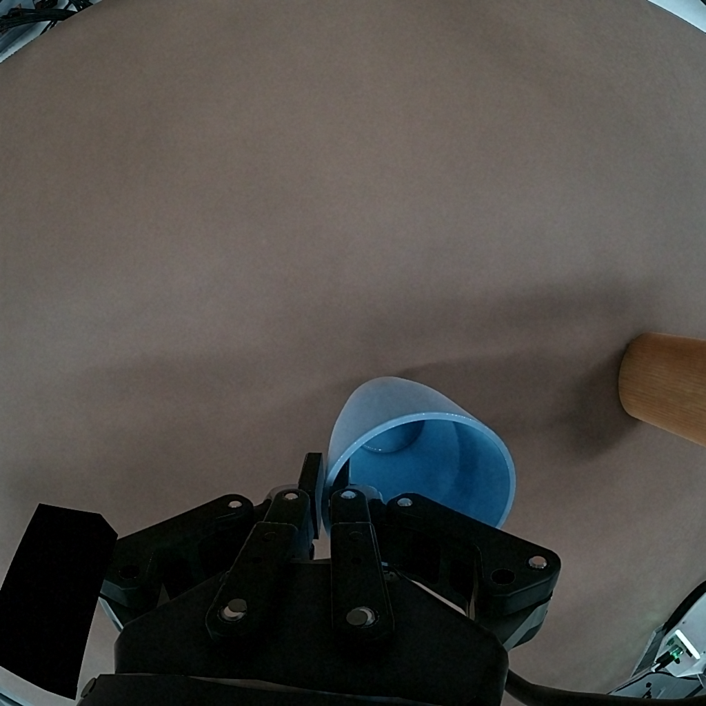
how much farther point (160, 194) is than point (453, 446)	4.1 cm
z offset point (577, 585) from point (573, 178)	5.8 cm
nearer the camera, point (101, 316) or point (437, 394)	point (437, 394)
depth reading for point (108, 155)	22.5 cm
